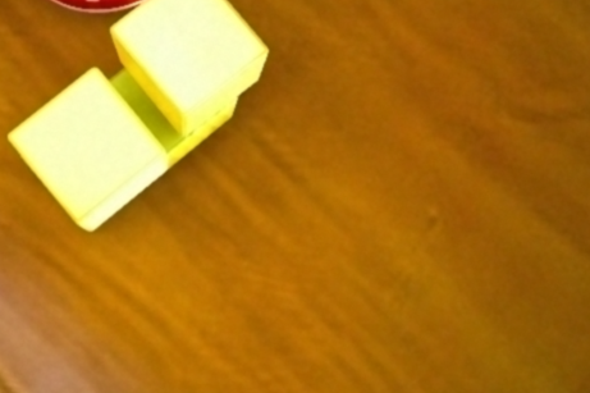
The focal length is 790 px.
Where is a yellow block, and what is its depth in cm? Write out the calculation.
Position in the image: (82, 168)
Edges: (46, 185), (135, 113)
Size in pixels = √((135 - 46)² + (185 - 113)²) = 114 px
Actual size ≈ 2.9 cm
Depth = focal length · actual size / size in pixels = 790 · 2.9 / 114 = 20.1 cm
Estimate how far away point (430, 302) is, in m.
0.254
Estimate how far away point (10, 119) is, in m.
0.260
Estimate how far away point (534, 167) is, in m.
0.260
